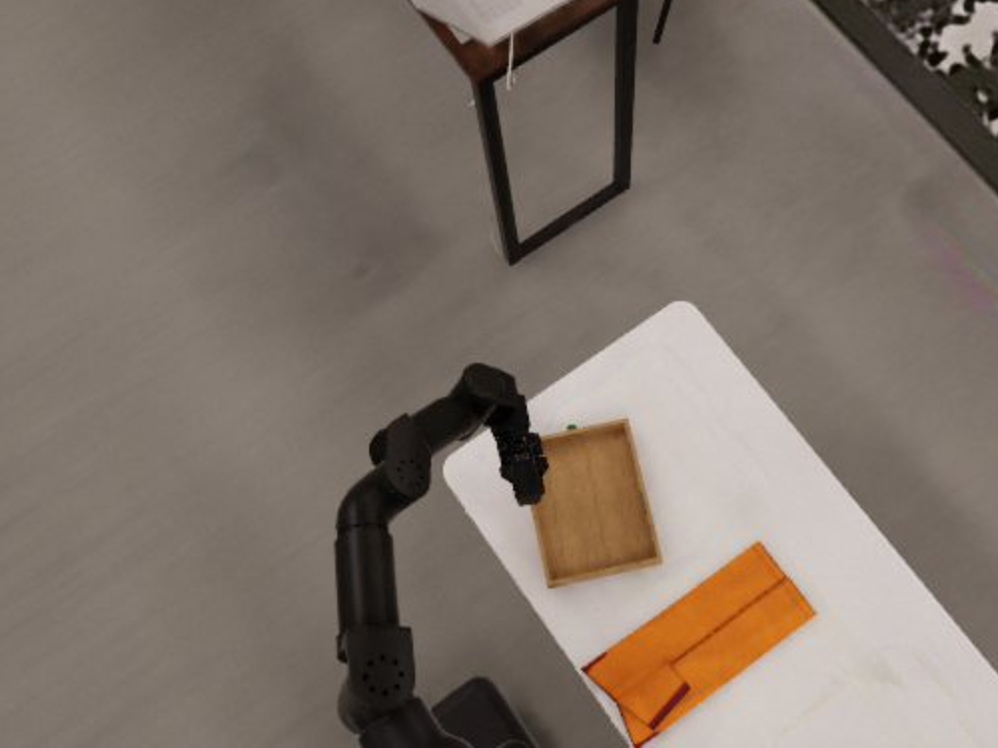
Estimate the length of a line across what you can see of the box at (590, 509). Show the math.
Actual size ≈ 28.7 cm
Endpoints: (572, 425), (605, 576)
Size in the image = √((605 − 572)² + (576 − 425)²) = 155 px
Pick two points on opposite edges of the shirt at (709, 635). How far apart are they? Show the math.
Actual size ≈ 38.5 cm
Endpoints: (616, 703), (790, 578)
Size in the image = √((790 − 616)² + (703 − 578)²) = 214 px
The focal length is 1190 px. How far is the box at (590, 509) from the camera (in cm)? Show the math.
Distance = focal length × actual size ÷ size in the image = 1190 × 28.7 ÷ 155 = 220.3 cm
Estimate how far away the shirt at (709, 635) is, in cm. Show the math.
Distance = focal length × actual size ÷ size in the image = 1190 × 38.5 ÷ 214 = 214.1 cm
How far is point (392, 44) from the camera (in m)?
3.498
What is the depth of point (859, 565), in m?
2.176
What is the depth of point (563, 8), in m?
2.421
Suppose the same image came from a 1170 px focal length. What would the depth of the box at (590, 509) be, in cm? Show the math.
Distance = focal length × actual size ÷ size in the image = 1170 × 28.7 ÷ 155 = 216.6 cm
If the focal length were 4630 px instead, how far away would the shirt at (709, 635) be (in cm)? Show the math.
Distance = focal length × actual size ÷ size in the image = 4630 × 38.5 ÷ 214 = 833.0 cm
